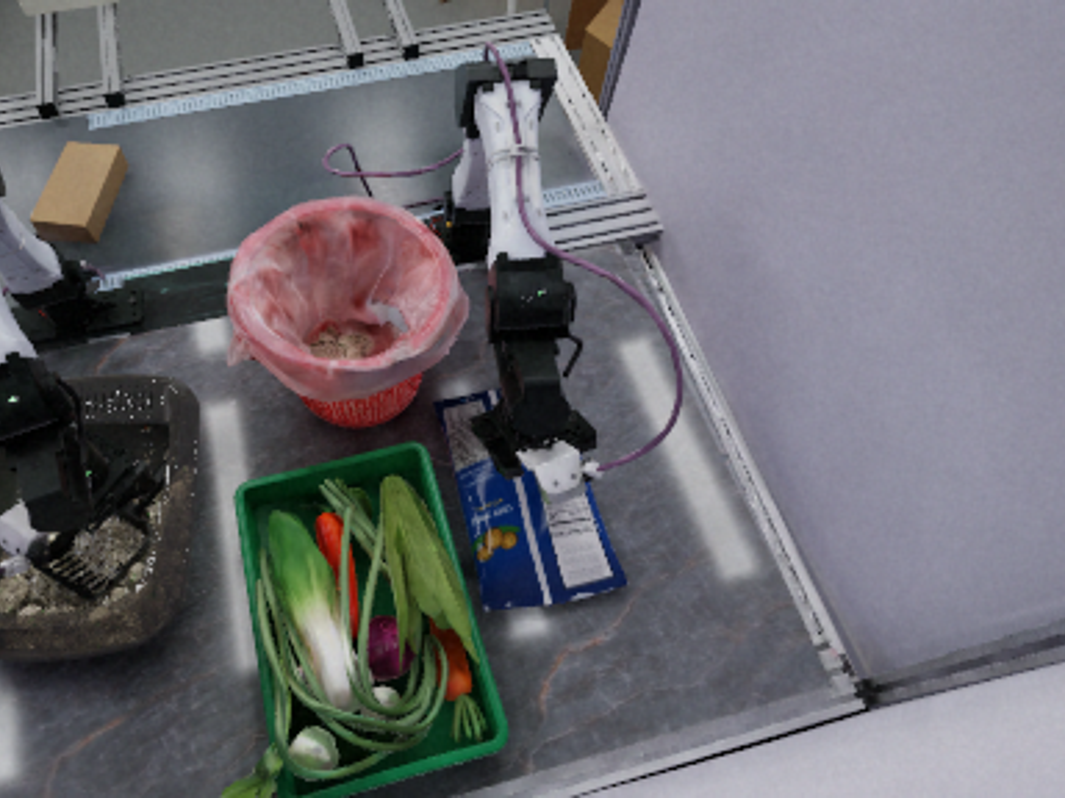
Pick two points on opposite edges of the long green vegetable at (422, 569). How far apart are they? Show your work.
True size ≈ 7.5 cm
Edges: (388, 574), (454, 566)
Size in the image = √((454 - 388)² + (574 - 566)²) = 66 px
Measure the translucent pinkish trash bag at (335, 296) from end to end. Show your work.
True size ≈ 28.2 cm
Edges: (238, 247), (448, 354)
Size in the image = √((448 - 238)² + (354 - 247)²) = 236 px
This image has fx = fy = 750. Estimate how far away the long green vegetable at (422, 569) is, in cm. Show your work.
Distance = focal length · true size / size in the image = 750 · 7.5 / 66 = 85.2 cm
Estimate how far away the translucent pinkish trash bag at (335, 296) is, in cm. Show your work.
Distance = focal length · true size / size in the image = 750 · 28.2 / 236 = 89.6 cm
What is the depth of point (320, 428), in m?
1.03
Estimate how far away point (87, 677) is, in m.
0.87
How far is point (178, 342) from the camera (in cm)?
110.4
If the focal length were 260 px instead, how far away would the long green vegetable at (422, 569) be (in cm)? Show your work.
Distance = focal length · true size / size in the image = 260 · 7.5 / 66 = 29.5 cm
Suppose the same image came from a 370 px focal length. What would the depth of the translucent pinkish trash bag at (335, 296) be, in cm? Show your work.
Distance = focal length · true size / size in the image = 370 · 28.2 / 236 = 44.2 cm
